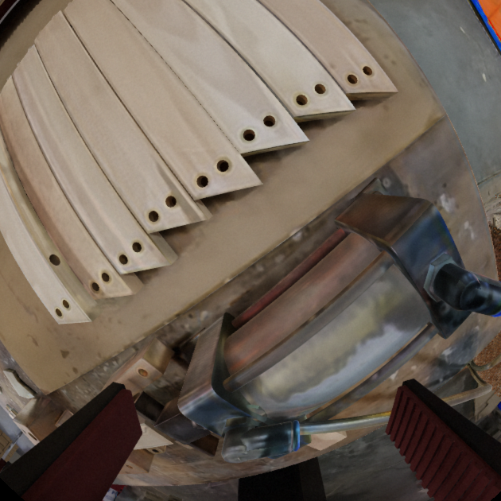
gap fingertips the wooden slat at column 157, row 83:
201 millimeters
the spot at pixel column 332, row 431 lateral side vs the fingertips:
right
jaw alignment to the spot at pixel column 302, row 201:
right 32 millimeters, up 89 millimeters
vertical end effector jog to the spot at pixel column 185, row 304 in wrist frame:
up 2 millimeters
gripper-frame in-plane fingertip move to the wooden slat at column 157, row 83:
left 76 millimeters, up 173 millimeters
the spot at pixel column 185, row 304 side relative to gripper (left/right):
left
